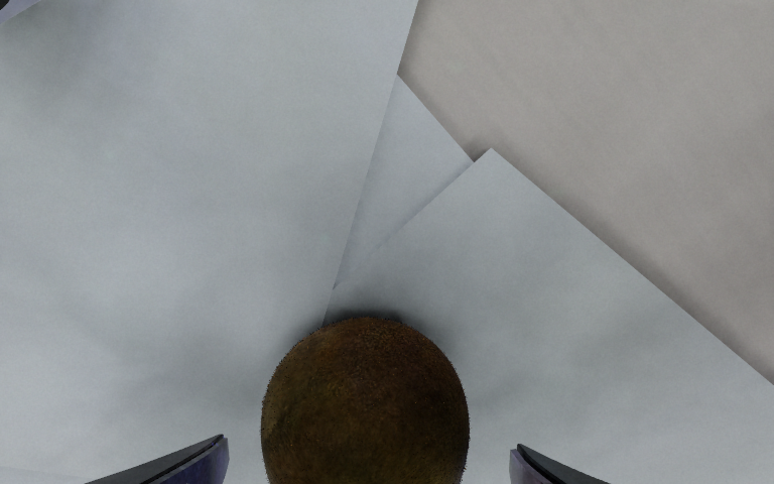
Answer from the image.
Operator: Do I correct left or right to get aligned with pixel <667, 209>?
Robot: right
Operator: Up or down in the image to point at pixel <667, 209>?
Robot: up
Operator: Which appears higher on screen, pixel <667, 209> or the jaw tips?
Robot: pixel <667, 209>
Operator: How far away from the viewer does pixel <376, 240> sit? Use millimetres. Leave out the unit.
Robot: 159
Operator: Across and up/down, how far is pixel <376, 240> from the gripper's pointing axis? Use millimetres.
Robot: 2 right, 54 up
